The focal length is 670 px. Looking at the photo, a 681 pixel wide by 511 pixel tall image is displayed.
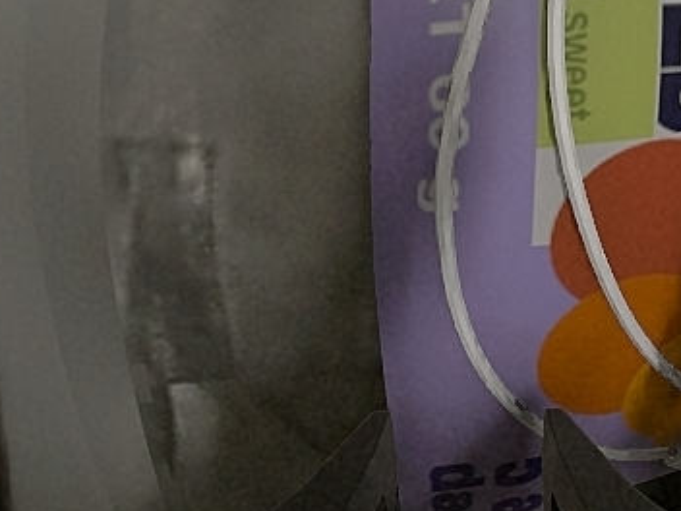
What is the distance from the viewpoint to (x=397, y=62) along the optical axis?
0.099m

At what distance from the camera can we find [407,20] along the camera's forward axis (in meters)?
0.095

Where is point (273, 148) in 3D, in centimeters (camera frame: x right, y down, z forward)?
(-1.3, -2.1, 13.1)

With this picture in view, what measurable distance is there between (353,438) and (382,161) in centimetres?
4.4

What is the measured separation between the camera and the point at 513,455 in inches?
5.06

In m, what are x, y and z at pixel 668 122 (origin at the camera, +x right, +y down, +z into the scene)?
(0.052, -0.021, 0.096)

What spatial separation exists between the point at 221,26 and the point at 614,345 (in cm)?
9.5

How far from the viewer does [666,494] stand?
0.567ft

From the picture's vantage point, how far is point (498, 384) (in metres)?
0.116

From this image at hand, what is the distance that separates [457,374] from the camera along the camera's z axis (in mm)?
120

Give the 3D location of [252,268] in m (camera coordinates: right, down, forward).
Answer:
(-0.019, 0.003, 0.143)

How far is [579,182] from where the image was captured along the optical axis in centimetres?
9.8

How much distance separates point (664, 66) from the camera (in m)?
0.093

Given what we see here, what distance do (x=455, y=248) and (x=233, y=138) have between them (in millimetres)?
50

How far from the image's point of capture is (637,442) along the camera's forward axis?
0.131 m
